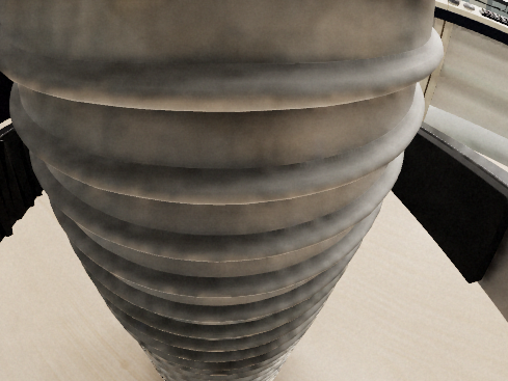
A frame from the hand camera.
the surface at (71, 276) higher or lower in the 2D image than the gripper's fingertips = lower
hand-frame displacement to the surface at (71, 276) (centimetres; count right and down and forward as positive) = [-11.6, 15.0, 9.4]
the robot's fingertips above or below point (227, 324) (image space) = above
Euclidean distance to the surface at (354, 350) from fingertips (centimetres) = 19.3
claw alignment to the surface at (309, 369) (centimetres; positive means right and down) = [6.1, 16.6]
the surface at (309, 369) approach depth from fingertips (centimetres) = 2.6
